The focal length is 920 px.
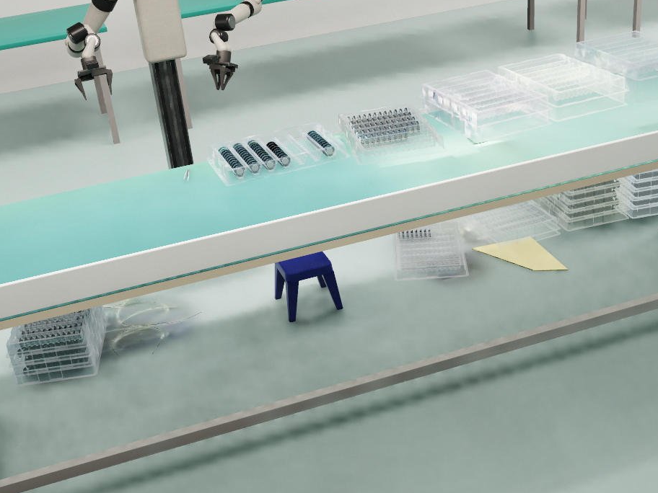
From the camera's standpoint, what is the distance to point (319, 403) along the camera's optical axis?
2.878 m

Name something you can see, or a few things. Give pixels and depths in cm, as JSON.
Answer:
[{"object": "clear slotted tray", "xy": [421, 243], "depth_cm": 402.4}, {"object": "pale yellow sheet", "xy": [528, 251], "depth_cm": 393.6}, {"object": "blue plastic stool", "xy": [293, 270], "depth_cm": 358.1}]

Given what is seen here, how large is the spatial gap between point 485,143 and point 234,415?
4.109ft

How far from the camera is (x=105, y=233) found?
9.193 feet

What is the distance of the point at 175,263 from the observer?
98.14 inches

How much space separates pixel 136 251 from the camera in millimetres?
2673

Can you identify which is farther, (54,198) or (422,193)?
(54,198)

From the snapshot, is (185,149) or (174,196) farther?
(185,149)

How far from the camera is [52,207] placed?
303.1cm

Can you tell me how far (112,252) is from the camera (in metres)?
2.681

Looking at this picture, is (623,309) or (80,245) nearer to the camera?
(80,245)

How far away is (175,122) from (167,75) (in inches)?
8.15

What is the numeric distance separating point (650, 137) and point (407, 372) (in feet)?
3.457

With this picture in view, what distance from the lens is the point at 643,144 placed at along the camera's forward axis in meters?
2.854

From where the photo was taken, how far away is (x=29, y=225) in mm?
2917

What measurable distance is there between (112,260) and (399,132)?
1.234 metres

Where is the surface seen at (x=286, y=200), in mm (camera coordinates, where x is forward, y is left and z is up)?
(2896, 133, 146)

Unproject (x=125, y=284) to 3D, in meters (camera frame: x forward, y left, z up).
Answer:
(2.469, 0.546, -0.102)
